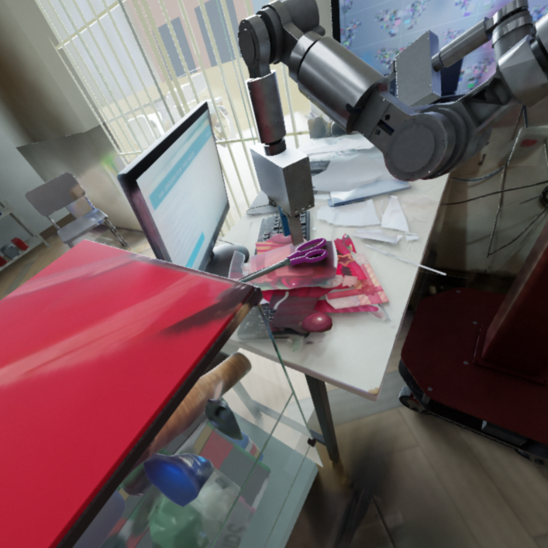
Does the point at (533, 359) sit beyond the 40 centimetres mark from the camera? True or false? Answer: true
Does the white paper sheet at (359, 172) sit beyond the 38 centimetres mark from the camera? True or false? Answer: true
Does the red printed gift box at (327, 268) sit beyond the 40 centimetres mark from the camera? True or false? Answer: true
